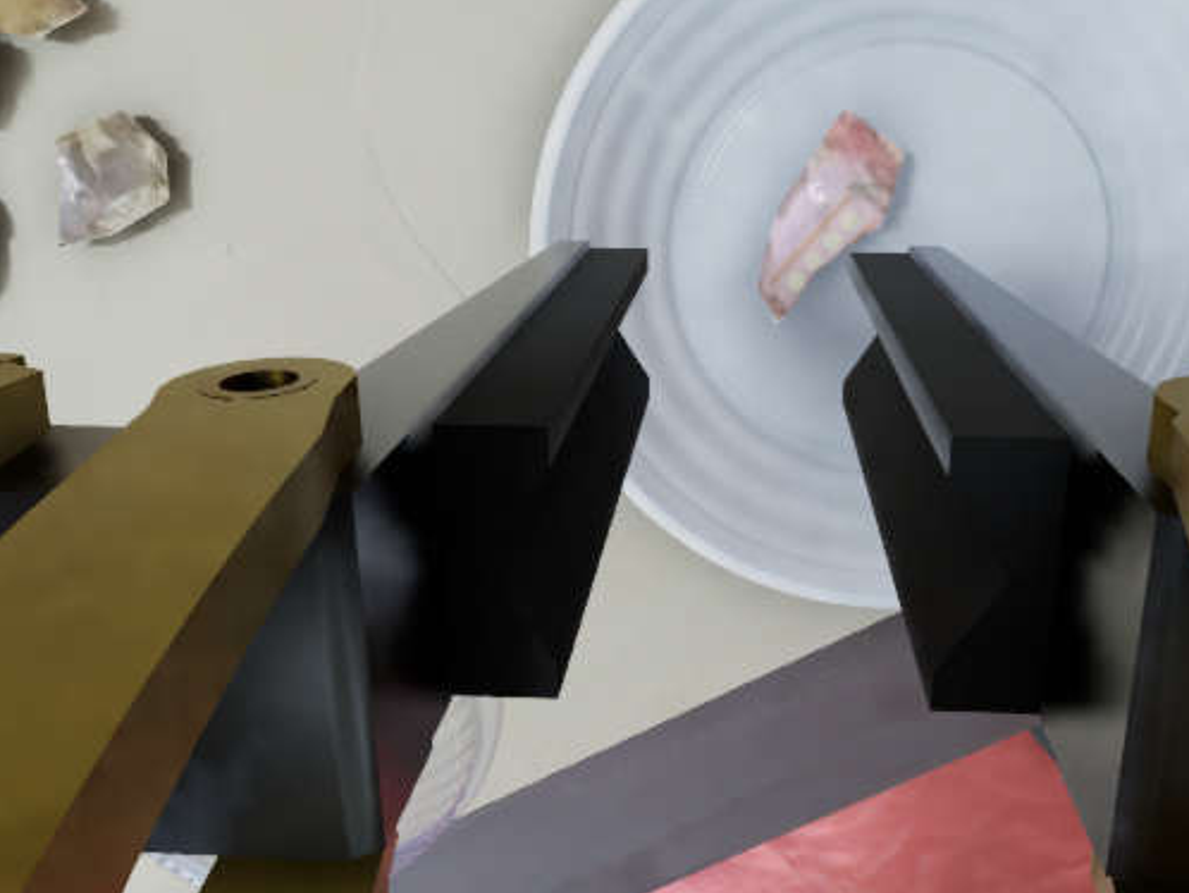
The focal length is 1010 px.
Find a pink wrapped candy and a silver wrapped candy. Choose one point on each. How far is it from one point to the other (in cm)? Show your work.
Pink wrapped candy: at (841, 165), depth ≈ 16.8 cm
Silver wrapped candy: at (99, 204), depth ≈ 17.7 cm
Gap across the image ≈ 13.0 cm
Depth gap = 17.7 − 16.8 = 0.9 cm
Distance = √(gap across the image² + depth gap²) = √(13.0² + 0.9²) = 13.0 cm
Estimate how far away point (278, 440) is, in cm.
4.6
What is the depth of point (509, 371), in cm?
7.6
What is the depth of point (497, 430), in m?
0.064
